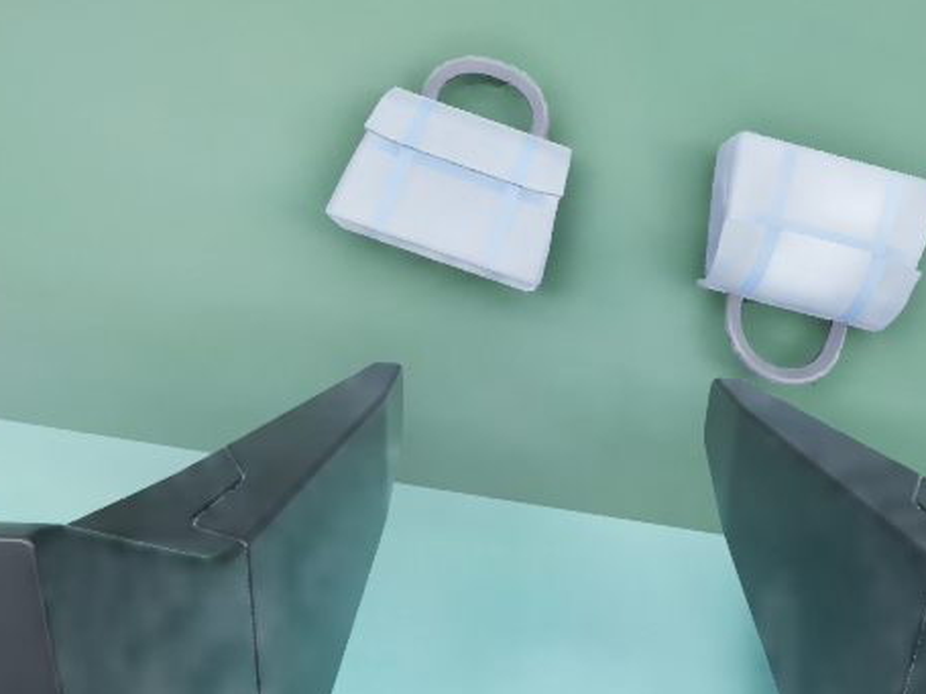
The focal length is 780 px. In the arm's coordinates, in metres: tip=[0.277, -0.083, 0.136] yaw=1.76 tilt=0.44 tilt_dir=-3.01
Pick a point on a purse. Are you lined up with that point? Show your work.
Purse: pixel (794, 245)
Spot straight below the gripper: (529, 383)
Offset right in the image: about 0.053 m
Offset up in the image: about 0.032 m
Image right, in the arm's axes = (cos(yaw), sin(yaw)) = (cos(1.76), sin(1.76)) = (-0.188, 0.982)
Image up, in the arm's axes = (-sin(yaw), cos(yaw)) = (-0.982, -0.188)
Move = offset right * image right + offset up * image up = 0.053 * (-0.188, 0.982) + 0.032 * (-0.982, -0.188) = (-0.041, 0.046) m
Target = tip + move = (0.277, -0.083) + (-0.041, 0.046) = (0.236, -0.037) m
Length of the move = sqrt((-0.041)^2 + 0.046^2) = 0.062 m
Lined up (within 0.02 m)? 0.062 >= 0.02, so no
